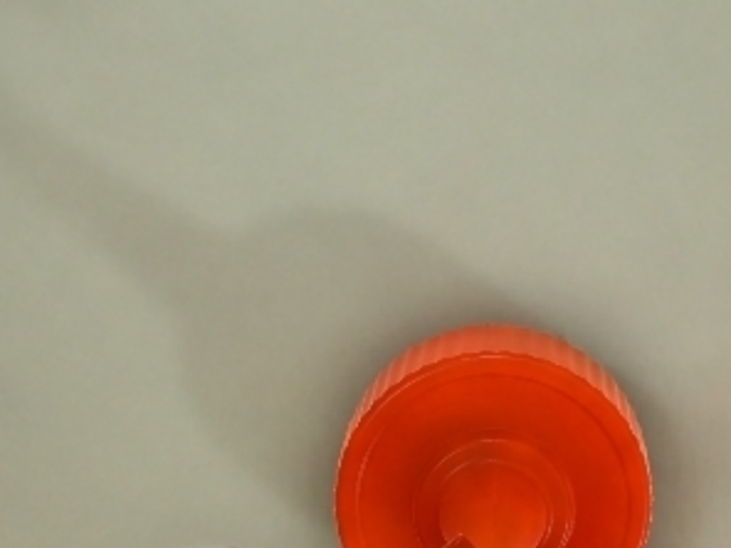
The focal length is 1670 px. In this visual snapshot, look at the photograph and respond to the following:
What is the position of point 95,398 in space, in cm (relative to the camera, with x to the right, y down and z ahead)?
(-3.7, 1.7, 23.2)

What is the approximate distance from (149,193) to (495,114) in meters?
0.047

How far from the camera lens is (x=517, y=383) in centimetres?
21.1

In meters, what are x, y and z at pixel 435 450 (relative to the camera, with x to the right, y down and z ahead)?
(0.009, 0.023, 0.213)

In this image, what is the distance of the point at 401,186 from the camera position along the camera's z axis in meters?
0.223

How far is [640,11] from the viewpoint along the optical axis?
21.6 centimetres

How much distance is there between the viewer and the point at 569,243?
222 millimetres

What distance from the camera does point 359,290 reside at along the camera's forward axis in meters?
0.226

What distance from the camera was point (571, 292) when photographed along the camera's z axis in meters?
0.224

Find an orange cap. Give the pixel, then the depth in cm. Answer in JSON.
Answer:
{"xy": [554, 509], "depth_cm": 21.1}

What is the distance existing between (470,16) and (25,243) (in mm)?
67

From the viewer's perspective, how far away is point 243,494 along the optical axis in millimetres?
233

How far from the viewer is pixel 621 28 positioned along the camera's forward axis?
0.711ft
